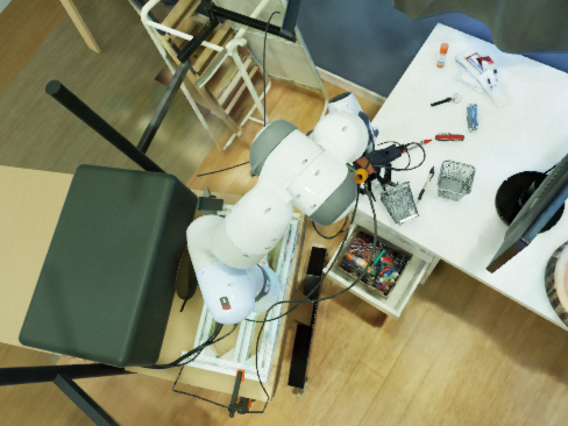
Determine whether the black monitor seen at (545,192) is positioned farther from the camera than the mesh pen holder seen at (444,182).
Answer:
Nope
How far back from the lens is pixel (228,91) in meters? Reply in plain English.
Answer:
It's roughly 2.52 metres from the lens.
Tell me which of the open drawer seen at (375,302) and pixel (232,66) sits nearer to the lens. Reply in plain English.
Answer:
The open drawer seen at (375,302), by the look of it.
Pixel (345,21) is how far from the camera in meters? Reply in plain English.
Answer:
Estimated at 1.89 metres.
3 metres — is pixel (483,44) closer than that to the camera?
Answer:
Yep
